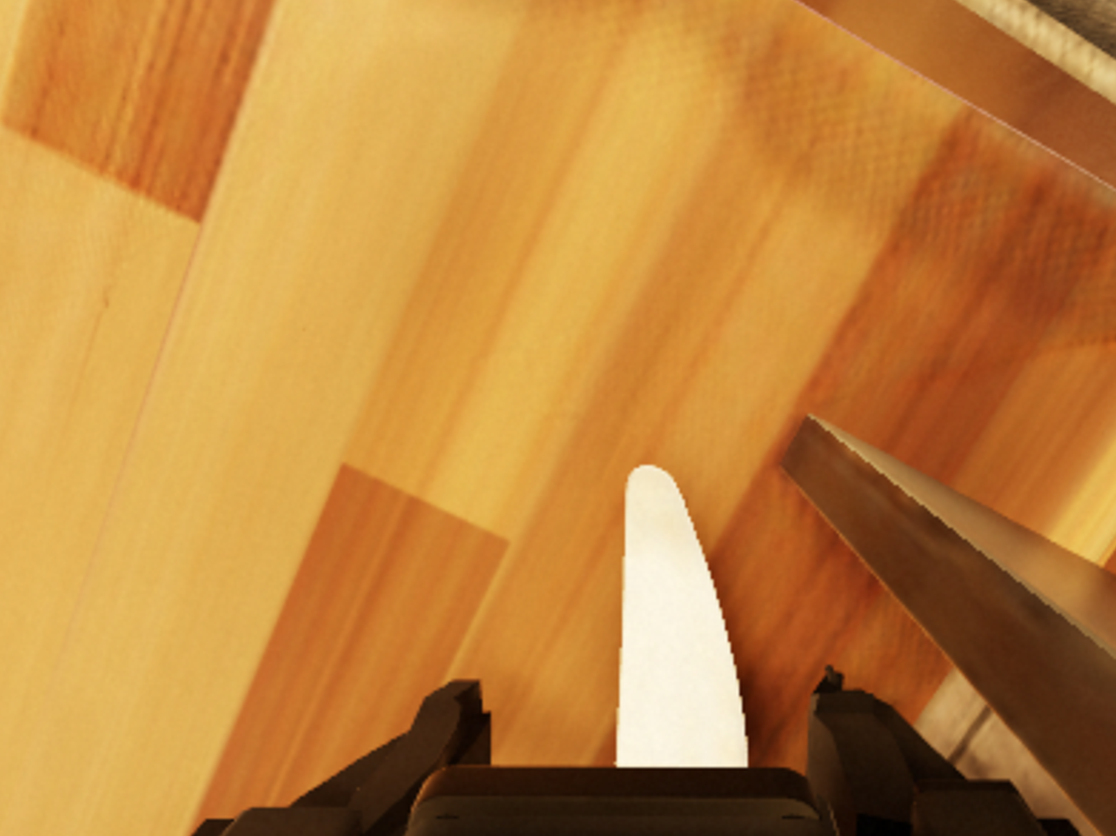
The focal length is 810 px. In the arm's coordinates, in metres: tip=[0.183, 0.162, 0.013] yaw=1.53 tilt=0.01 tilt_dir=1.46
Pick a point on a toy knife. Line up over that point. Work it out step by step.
Toy knife: at (663, 646)
Going straight down, the gripper lands at: (650, 691)
Error right in the picture ≈ 0.003 m
Error up in the picture ≈ 0.008 m
Picture right, in the arm's axes = (cos(yaw), sin(yaw)) = (cos(1.53), sin(1.53)) = (0.041, 0.999)
Picture up, in the arm's axes = (-sin(yaw), cos(yaw)) = (-0.999, 0.041)
Move = error right * picture right + error up * picture up = 0.003 * (0.041, 0.999) + 0.008 * (-0.999, 0.041) = (-0.008, 0.003) m
Goal = tip + move = (0.183, 0.162) + (-0.008, 0.003) = (0.175, 0.165) m
Distance to move = sqrt((-0.008)^2 + 0.003^2) = 0.009 m
Lined up already (within 0.02 m)? 0.009 < 0.02, so yes
